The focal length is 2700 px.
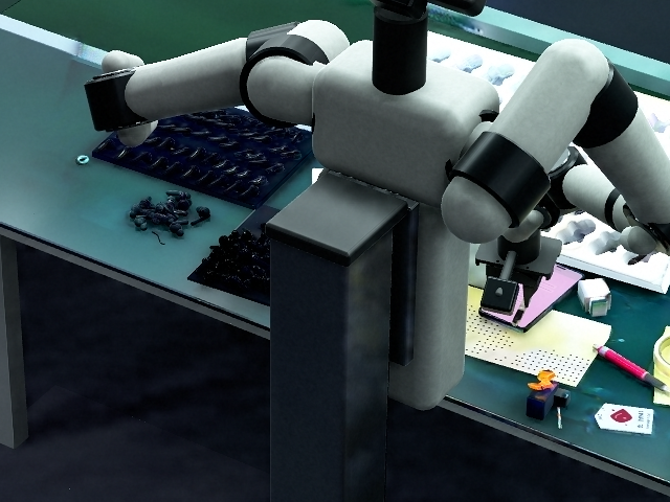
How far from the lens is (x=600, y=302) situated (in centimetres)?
359.5

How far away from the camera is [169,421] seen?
459.4 centimetres

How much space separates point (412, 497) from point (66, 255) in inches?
37.13

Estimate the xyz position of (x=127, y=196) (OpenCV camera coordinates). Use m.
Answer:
(-0.295, -0.078, 3.831)

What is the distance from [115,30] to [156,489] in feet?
2.539

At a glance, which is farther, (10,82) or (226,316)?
(10,82)

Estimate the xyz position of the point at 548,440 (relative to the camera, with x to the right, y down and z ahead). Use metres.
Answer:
(0.270, 0.241, 3.422)

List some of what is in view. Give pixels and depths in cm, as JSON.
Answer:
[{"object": "small white block", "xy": [596, 297], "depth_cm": 360.3}, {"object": "dark blue block", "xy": [550, 392], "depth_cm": 342.7}, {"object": "white packet", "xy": [613, 412], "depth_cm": 343.6}]

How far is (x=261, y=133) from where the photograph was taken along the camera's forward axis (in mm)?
3951

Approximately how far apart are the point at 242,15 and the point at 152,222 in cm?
61.0

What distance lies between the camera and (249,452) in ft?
14.862

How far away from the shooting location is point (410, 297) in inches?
120.11

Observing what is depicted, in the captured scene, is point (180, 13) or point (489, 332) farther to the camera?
point (180, 13)

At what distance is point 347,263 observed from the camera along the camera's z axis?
2.897m

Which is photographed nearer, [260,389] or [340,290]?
[340,290]

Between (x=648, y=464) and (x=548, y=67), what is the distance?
651mm

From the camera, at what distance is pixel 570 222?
3.681 m

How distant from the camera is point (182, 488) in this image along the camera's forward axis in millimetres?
4450
